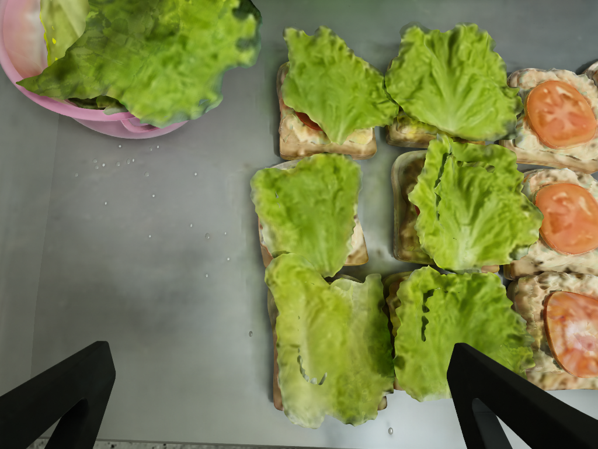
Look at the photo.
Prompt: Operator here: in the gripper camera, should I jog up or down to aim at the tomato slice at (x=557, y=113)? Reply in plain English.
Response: To point right at the tomato slice at (x=557, y=113), the image-frame shift for the gripper is up.

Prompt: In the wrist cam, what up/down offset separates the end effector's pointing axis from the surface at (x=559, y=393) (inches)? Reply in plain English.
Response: In the gripper frame, the vertical correction needed to align with the surface at (x=559, y=393) is 6.8 in down.

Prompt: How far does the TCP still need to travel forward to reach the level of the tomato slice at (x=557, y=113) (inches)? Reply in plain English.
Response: Counting only the direction the gripper points, the tomato slice at (x=557, y=113) is ahead of the jaw tips by 9.8 in.

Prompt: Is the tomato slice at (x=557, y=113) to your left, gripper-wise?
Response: no

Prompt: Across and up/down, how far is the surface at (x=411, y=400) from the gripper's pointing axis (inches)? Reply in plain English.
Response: Aligning the claw with the surface at (x=411, y=400) in the end effector's frame takes 3.9 in right and 6.8 in down.

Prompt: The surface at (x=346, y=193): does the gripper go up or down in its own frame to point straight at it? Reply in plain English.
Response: In the gripper's own frame, the vertical direction toward the surface at (x=346, y=193) is down.

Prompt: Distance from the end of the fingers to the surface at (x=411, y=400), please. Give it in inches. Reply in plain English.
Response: Distance from the claw tips to the surface at (x=411, y=400) is estimated at 9.2 in.

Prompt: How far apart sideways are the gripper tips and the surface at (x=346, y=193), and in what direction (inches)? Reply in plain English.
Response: In the left-right direction, the surface at (x=346, y=193) is displaced from the claw by 1.9 in right.

